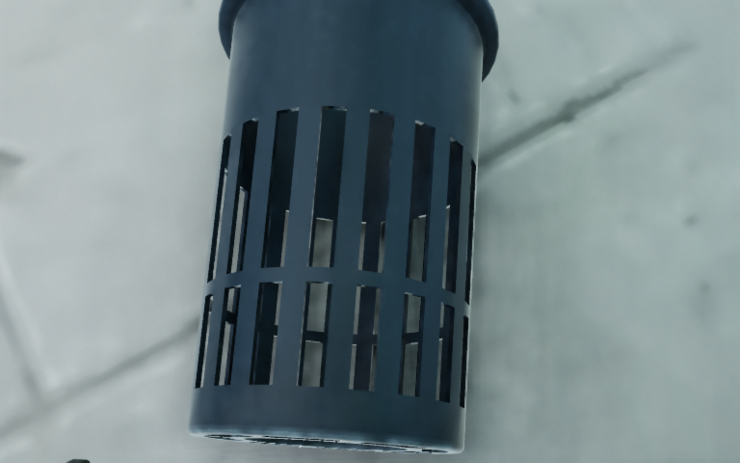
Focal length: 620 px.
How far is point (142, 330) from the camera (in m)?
0.183
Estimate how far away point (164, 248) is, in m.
0.193
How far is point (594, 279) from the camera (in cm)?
19.2
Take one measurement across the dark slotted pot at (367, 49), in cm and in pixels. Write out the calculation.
Actual size ≈ 6.7 cm
Edges: (212, 209), (474, 229)
Size in the image = √((474 − 212)² + (229 − 209)²) = 263 px
